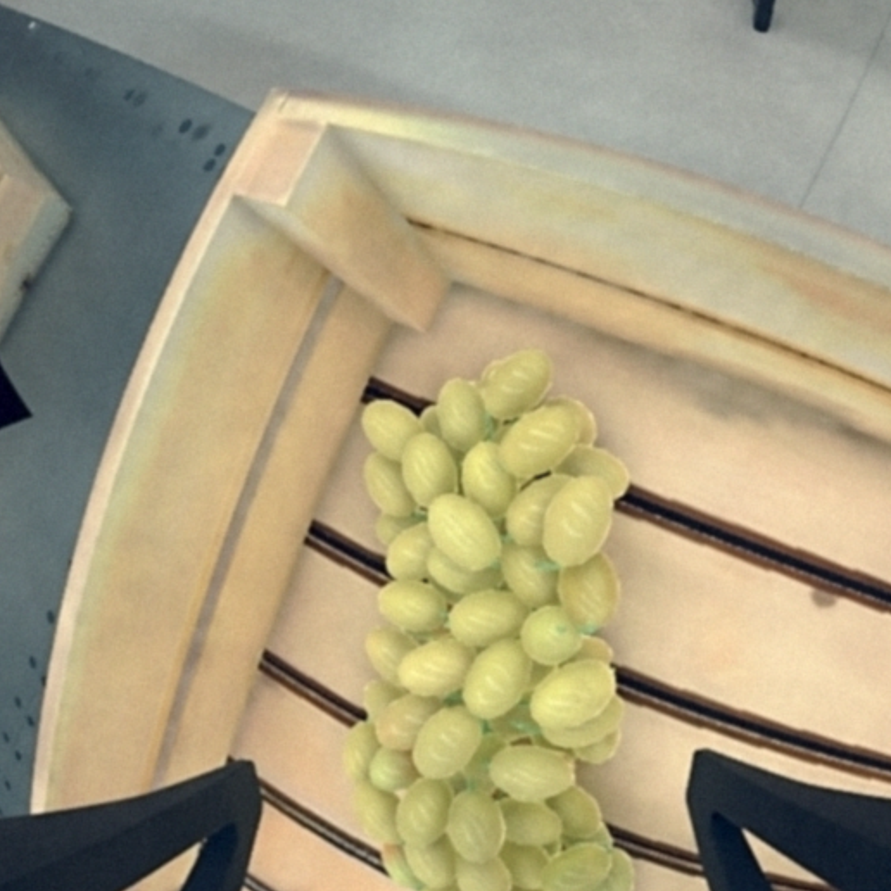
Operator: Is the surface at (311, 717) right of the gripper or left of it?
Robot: left
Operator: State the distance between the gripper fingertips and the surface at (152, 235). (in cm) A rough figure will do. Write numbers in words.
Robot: thirty-seven centimetres
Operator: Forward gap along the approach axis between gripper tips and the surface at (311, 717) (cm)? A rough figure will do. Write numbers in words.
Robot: fifteen centimetres
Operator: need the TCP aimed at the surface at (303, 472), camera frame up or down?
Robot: up
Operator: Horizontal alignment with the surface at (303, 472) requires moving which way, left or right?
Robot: left
